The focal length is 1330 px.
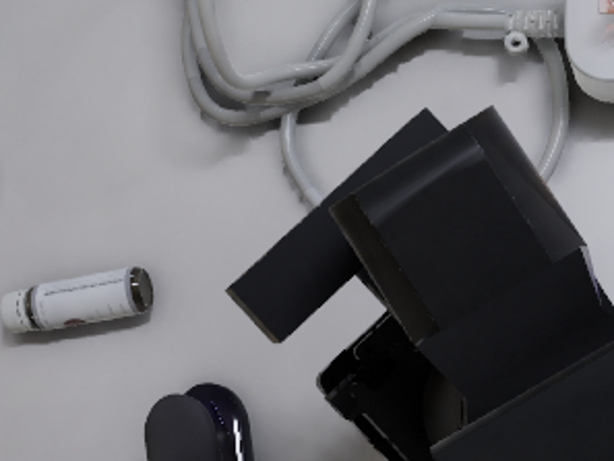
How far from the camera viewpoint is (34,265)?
706 millimetres

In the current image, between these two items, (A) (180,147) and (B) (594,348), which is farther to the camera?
(A) (180,147)

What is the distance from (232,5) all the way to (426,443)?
315 mm

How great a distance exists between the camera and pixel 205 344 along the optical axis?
670mm

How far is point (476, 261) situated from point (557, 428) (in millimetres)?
61

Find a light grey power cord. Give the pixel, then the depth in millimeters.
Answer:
[201, 38], 694 millimeters

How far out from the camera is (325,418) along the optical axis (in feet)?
2.119

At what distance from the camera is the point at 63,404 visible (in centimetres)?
68.3

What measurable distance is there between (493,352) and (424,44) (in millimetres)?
341

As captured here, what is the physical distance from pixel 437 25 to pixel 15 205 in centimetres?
24.5

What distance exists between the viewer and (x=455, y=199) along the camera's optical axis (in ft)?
1.181

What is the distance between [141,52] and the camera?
0.718 meters

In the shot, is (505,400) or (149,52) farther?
(149,52)

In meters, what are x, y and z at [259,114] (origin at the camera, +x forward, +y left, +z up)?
(0.678, 0.024, 0.059)

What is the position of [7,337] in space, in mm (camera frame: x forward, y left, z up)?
(700, 160, -57)

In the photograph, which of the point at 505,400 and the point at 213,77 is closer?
the point at 505,400

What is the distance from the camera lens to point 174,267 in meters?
0.684

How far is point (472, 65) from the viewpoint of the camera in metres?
0.667
